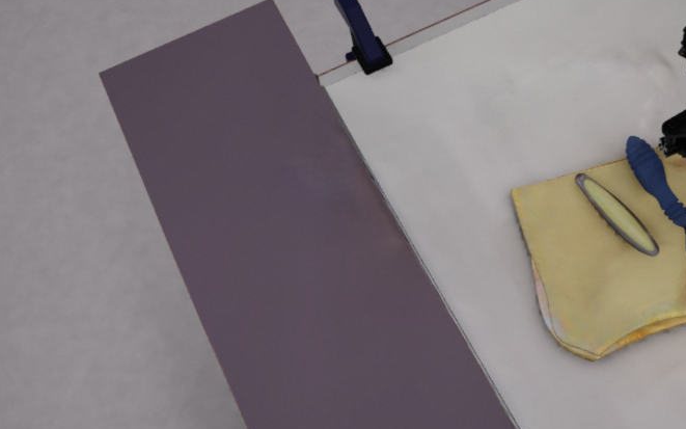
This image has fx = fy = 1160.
the blue-handled spoon @ x=645, y=166 z distance from camera (meters): 0.89
the spot at x=683, y=133 vs the slender utensil @ x=636, y=239 nearer camera: spot at x=683, y=133
the spot at x=466, y=189 camera depth (meters): 0.94
viewer distance to the spot at x=379, y=132 (meters): 0.98
the spot at x=377, y=81 depth estimate (meters): 1.01
